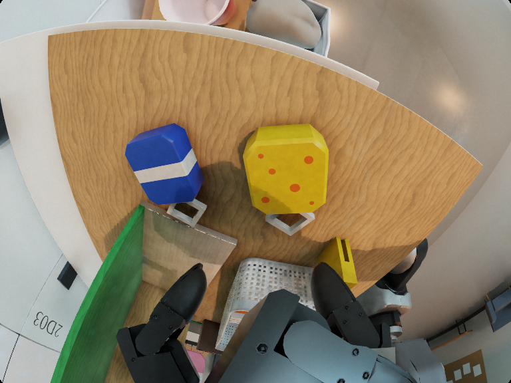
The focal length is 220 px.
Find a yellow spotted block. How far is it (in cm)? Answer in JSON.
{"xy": [292, 162], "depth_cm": 11.4}
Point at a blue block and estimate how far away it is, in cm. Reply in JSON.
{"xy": [171, 166], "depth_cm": 12.8}
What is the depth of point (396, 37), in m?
0.586
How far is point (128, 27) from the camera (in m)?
0.097
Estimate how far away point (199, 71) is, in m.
0.109
